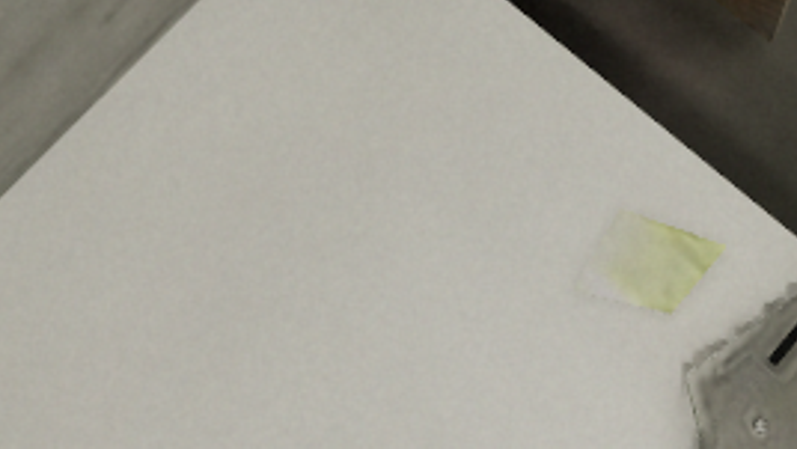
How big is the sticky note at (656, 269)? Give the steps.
True size ≈ 8.2 cm
Edge pixels: (598, 249), (695, 283)
Apparent size = √((695 − 598)² + (283 − 249)²) = 103 px
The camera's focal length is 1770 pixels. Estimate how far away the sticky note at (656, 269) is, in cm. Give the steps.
Depth = focal length × true size / apparent size = 1770 × 8.2 / 103 = 140.9 cm
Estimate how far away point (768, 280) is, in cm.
141.0
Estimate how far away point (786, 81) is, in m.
2.15
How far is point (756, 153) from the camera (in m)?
2.12
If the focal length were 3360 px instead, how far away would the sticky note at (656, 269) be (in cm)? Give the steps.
Depth = focal length × true size / apparent size = 3360 × 8.2 / 103 = 267.5 cm
